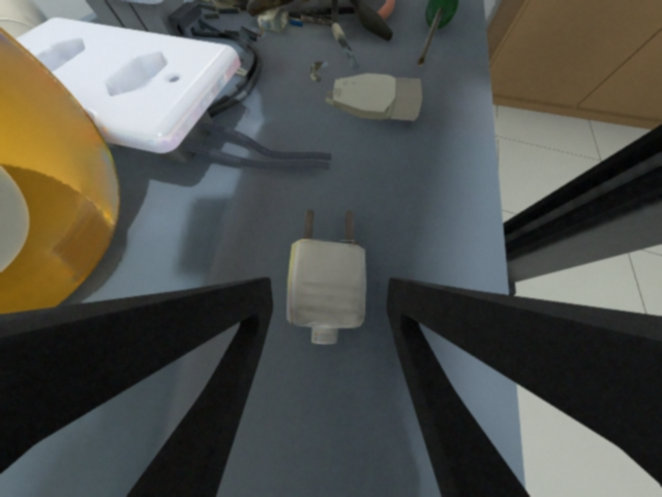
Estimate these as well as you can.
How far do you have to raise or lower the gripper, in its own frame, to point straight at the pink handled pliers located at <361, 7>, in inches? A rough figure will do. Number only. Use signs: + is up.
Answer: 8
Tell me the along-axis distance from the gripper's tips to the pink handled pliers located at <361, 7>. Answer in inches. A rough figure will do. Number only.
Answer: 7
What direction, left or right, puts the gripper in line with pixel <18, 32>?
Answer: left
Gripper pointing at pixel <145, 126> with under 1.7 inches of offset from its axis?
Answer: no
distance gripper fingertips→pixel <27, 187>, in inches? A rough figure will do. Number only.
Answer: 5
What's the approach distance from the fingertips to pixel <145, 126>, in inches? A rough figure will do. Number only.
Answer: 1
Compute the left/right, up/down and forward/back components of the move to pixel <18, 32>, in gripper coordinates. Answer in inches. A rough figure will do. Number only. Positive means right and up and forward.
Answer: -7, 5, 3
